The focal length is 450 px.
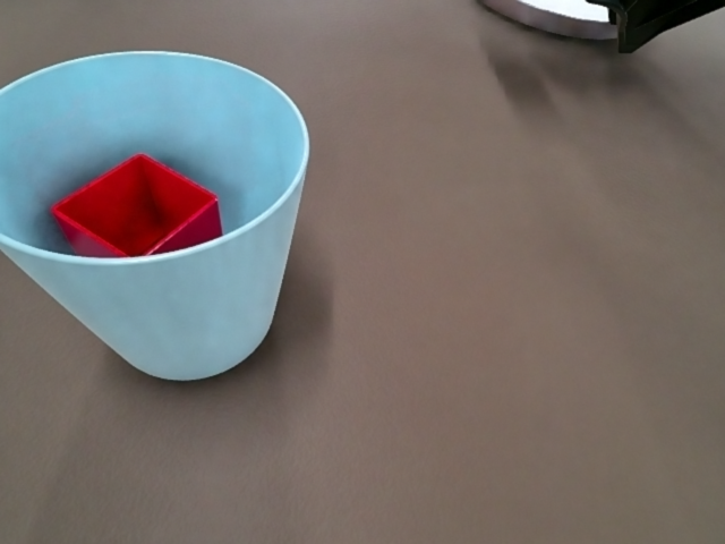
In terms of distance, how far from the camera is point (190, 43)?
0.930 feet

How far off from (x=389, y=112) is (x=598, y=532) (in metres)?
0.224

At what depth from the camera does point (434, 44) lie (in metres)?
0.328

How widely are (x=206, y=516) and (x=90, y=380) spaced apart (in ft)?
0.197

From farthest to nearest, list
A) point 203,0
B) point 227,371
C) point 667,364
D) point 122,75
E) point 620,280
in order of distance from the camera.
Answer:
1. point 203,0
2. point 620,280
3. point 667,364
4. point 227,371
5. point 122,75

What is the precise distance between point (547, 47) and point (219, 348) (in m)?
0.350

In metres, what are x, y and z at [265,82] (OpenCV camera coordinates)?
(-0.027, -0.053, 0.125)

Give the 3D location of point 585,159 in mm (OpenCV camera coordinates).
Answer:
(132, -67, 267)

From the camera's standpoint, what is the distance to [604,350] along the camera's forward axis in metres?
0.185

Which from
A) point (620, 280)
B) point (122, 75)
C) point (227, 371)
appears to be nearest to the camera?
point (122, 75)

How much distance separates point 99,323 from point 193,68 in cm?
7.6

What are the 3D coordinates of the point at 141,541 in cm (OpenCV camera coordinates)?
(-6.1, 7.5, 12.5)

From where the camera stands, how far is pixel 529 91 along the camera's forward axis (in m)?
0.306

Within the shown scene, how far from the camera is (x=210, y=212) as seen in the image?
0.126 metres

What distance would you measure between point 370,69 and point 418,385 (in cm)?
21.8

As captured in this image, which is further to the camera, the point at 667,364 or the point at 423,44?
the point at 423,44

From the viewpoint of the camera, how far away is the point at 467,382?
168 mm

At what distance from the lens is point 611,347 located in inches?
7.35

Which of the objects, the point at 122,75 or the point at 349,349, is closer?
the point at 122,75

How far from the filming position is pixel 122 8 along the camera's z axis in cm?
29.8

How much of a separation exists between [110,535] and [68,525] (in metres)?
0.012

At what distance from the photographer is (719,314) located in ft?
0.677

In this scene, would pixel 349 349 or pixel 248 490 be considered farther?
pixel 349 349
